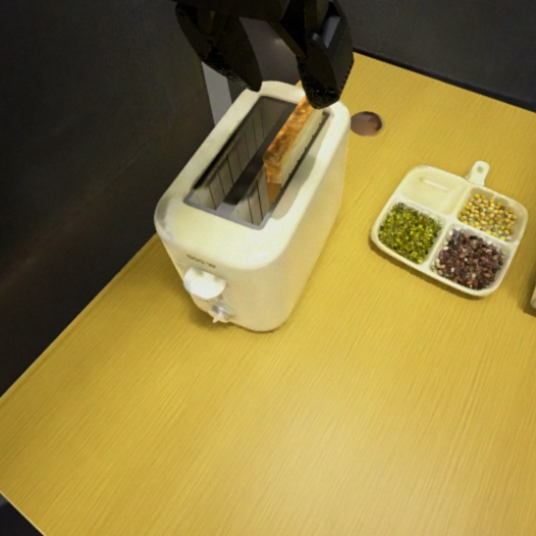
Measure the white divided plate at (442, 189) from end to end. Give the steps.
True size: about 16.8 cm
Opposite edges: (396, 188), (516, 248)
Size in pixels = sqrt((516 - 396)^2 + (248 - 188)^2) = 134 px
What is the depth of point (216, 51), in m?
0.258
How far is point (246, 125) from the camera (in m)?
0.403
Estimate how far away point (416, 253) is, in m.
0.491
